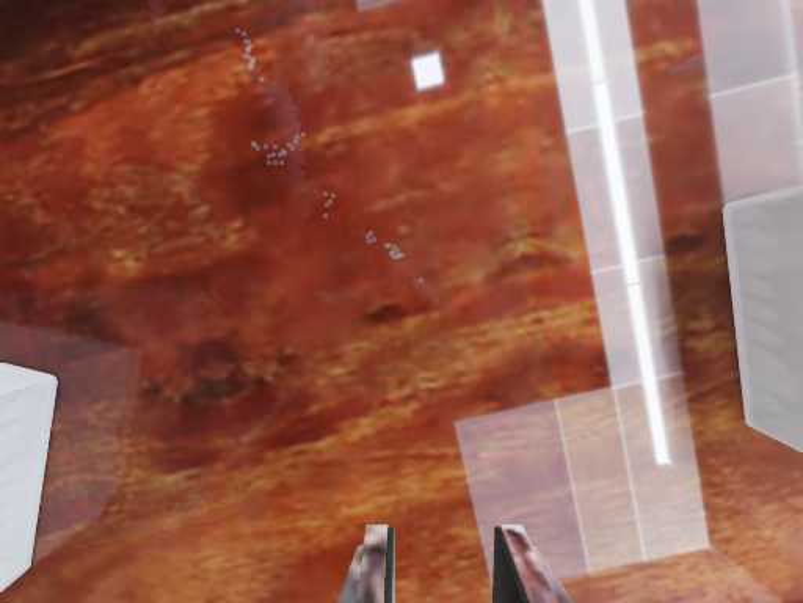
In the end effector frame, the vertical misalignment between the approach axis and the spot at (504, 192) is 106 mm up.
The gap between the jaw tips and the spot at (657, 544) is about 177 mm.
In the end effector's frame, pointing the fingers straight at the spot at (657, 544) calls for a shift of 129 mm right and 80 mm down.
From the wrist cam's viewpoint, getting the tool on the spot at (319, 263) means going up.
